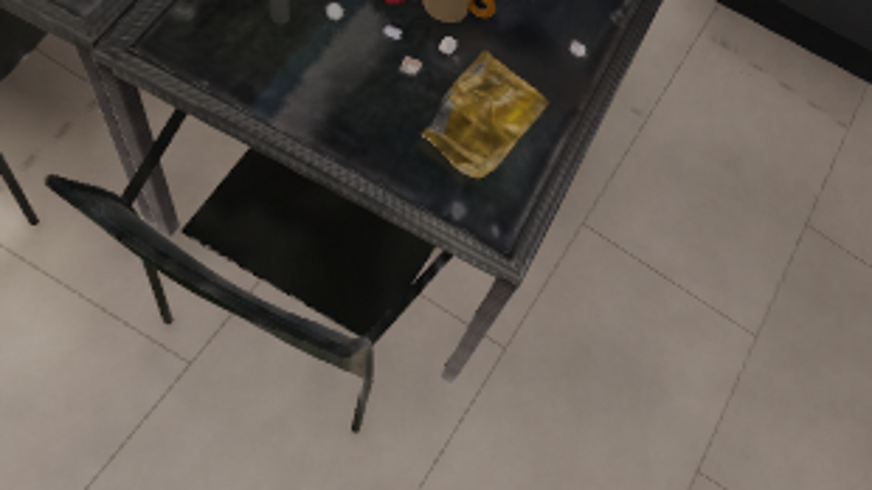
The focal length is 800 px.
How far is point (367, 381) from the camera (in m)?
1.528
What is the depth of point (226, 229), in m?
1.558
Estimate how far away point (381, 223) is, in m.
1.641
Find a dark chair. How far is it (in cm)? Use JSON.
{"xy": [347, 277], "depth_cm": 158.8}
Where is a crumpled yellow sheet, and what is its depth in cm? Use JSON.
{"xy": [496, 114], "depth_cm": 148.7}
